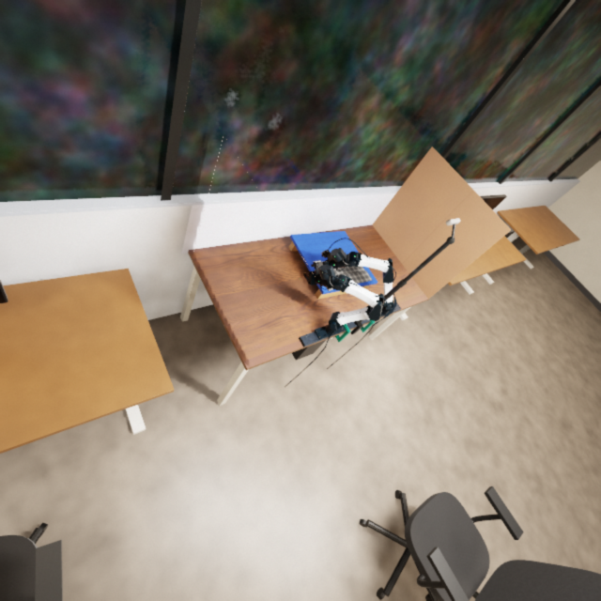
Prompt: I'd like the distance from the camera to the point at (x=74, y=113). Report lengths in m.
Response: 1.22

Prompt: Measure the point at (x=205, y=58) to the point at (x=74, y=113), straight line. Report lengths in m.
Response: 0.51

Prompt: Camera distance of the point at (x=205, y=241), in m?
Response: 2.08

